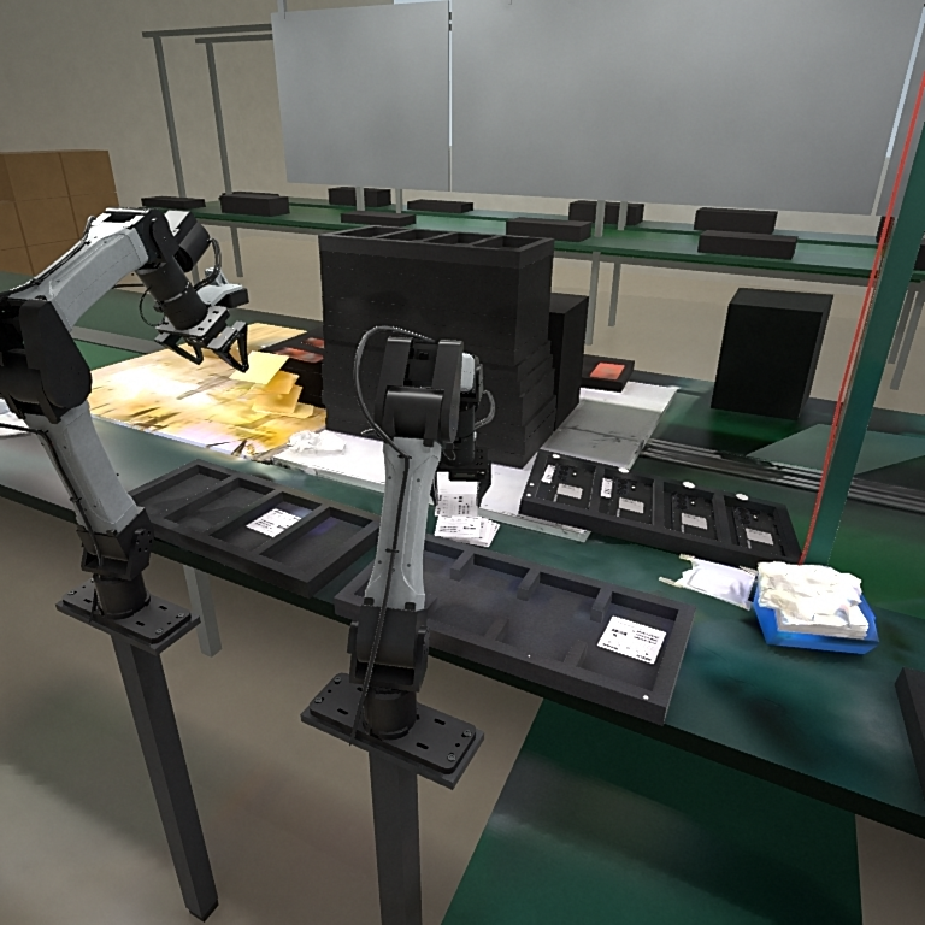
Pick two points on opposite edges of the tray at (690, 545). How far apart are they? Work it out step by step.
Physical size ≈ 48.7 cm
Opposite edges: (527, 481), (799, 544)
Size in the image = √((799 - 527)² + (544 - 481)²) = 279 px
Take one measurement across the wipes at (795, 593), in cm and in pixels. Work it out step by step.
Physical size ≈ 13.7 cm
Opposite edges: (760, 592), (859, 597)
Size in the image = √((859 - 760)² + (597 - 592)²) = 99 px
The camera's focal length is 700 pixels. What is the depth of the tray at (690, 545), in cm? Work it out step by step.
Depth = focal length × physical size / size in the image = 700 × 48.7 / 279 = 122.2 cm
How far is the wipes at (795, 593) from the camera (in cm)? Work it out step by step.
Depth = focal length × physical size / size in the image = 700 × 13.7 / 99 = 96.9 cm
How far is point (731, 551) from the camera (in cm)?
117.4
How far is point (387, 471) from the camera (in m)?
0.809
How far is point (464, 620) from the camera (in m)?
1.020
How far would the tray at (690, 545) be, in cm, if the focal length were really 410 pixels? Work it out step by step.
Depth = focal length × physical size / size in the image = 410 × 48.7 / 279 = 71.6 cm
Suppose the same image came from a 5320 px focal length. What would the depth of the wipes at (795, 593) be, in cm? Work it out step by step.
Depth = focal length × physical size / size in the image = 5320 × 13.7 / 99 = 736.2 cm
